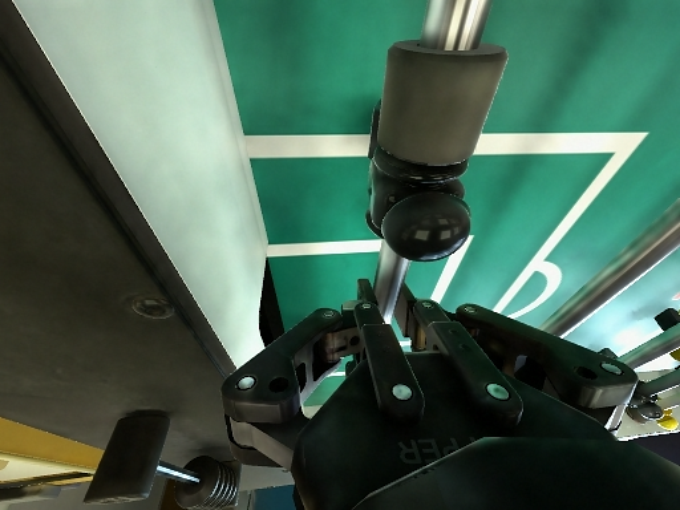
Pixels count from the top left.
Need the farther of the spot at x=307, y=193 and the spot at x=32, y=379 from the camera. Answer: the spot at x=307, y=193
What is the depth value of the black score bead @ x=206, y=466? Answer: 20.0 centimeters
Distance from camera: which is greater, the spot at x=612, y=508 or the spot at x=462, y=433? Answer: the spot at x=462, y=433
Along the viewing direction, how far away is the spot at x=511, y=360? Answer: 10.6 centimeters
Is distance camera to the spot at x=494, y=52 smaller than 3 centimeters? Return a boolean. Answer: false
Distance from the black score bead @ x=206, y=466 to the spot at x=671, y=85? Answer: 40.4 centimeters
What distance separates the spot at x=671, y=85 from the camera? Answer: 16.0 centimeters
